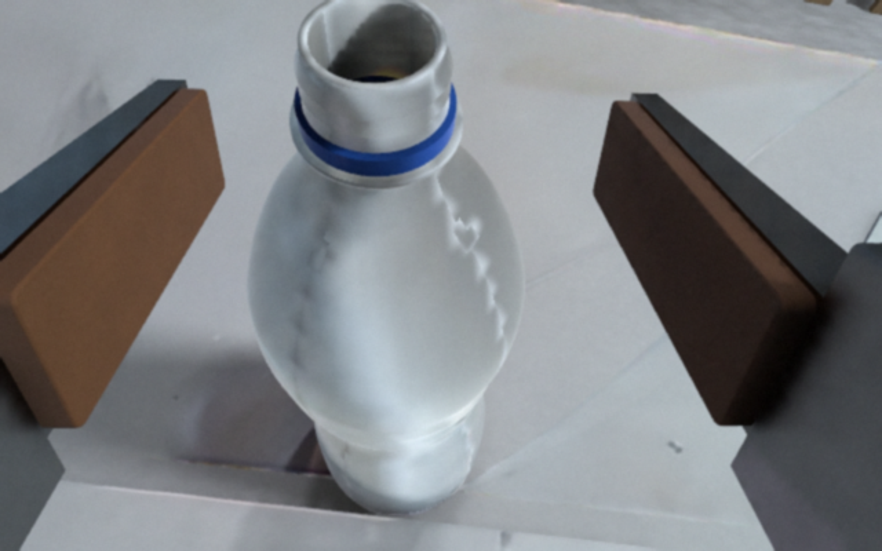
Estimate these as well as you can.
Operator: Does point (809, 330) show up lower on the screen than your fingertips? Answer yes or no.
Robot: Yes.
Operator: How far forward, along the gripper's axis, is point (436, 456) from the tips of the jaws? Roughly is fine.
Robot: Something like 6 centimeters.
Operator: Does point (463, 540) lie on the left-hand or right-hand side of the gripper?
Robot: It's right for point (463, 540).
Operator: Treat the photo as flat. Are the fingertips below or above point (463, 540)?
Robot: The fingertips appear above point (463, 540) in the photo.
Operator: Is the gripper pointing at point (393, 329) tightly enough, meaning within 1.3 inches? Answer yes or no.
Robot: no
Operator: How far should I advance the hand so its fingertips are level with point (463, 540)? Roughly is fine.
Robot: 7 centimeters along the approach axis.
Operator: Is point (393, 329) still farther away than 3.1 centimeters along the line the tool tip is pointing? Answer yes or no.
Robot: no
